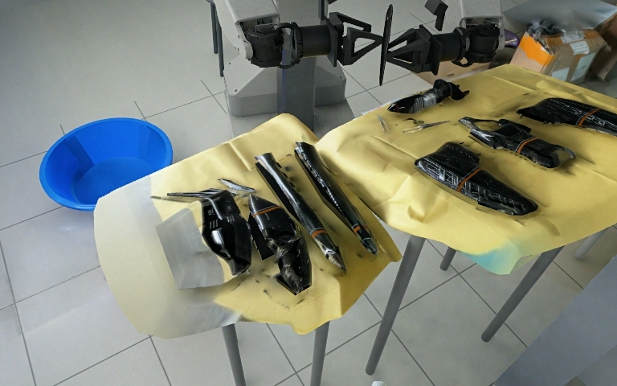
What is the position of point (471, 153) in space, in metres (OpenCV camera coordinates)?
(0.327, -0.078, 0.949)

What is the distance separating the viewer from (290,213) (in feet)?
3.098

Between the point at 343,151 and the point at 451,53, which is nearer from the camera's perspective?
the point at 451,53

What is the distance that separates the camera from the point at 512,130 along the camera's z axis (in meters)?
0.979

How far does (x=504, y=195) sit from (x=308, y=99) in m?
1.035

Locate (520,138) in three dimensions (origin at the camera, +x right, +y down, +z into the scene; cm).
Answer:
(42.6, -10.9, 95.2)

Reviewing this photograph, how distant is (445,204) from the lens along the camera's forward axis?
2.816 ft

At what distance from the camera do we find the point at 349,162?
1.053 m

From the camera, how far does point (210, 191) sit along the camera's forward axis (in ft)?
3.375

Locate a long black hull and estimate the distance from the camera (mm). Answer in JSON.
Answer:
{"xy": [296, 200], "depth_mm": 939}

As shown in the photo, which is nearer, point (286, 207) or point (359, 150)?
point (286, 207)

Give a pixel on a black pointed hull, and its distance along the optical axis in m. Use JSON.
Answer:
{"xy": [296, 276], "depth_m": 0.822}

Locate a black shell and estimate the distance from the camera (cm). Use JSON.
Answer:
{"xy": [218, 226], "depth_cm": 91.4}

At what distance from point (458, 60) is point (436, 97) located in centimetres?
14.8

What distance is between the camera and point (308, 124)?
1.829 metres

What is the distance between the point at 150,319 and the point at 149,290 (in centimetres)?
5.8

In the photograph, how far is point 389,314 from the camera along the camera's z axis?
119.1 centimetres

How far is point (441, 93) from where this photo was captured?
1.134 m

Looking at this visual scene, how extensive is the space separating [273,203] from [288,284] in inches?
7.42

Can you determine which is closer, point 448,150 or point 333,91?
point 448,150
